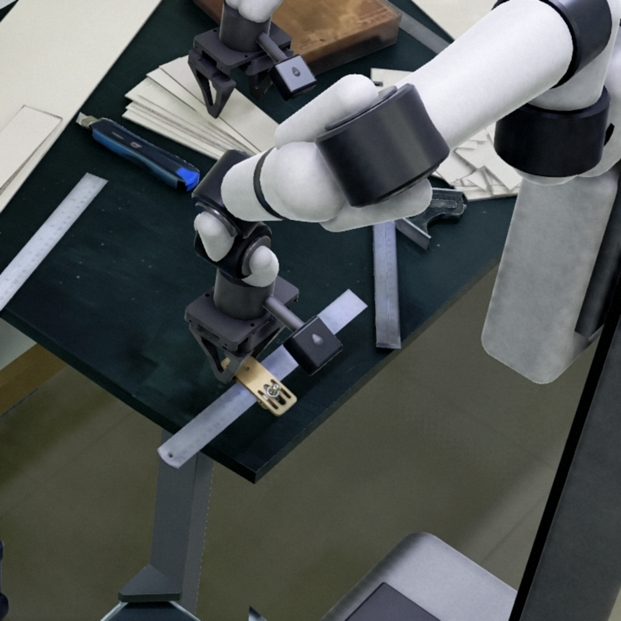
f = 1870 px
- How far is the spot at (344, 445) from me, looking through this camera (metres)?
- Roughly 3.04m
- I want to know how far the long off-white cardboard strip @ (149, 125) is from the camera. [metres]
- Roughly 2.26m
- Which one's further back, the spot at (278, 351) or the spot at (437, 576)?
- The spot at (437, 576)
